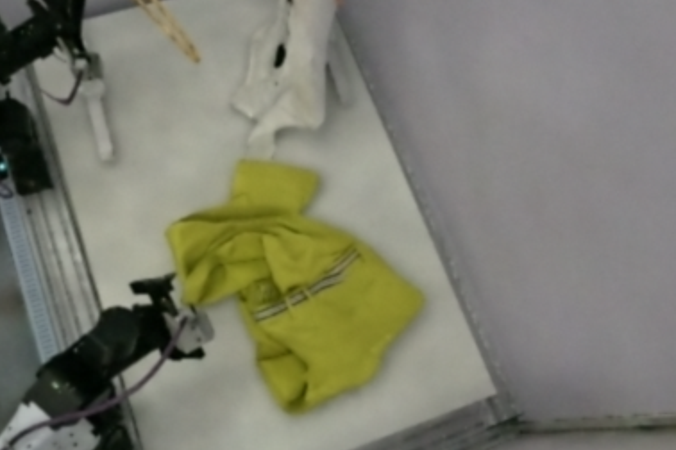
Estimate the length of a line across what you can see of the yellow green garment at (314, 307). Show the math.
Physical span: about 47.7 cm
Endpoints: (218, 205), (377, 373)
Span in pixels = sqrt((377 - 218)^2 + (373 - 205)^2) = 231 px
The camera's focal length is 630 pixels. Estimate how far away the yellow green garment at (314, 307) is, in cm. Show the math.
Depth = focal length * physical span / span in pixels = 630 * 47.7 / 231 = 130.1 cm
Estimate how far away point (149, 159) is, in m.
1.372
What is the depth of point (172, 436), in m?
1.226
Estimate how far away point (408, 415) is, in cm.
127.3
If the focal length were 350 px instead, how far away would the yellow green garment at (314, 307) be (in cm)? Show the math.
Depth = focal length * physical span / span in pixels = 350 * 47.7 / 231 = 72.3 cm
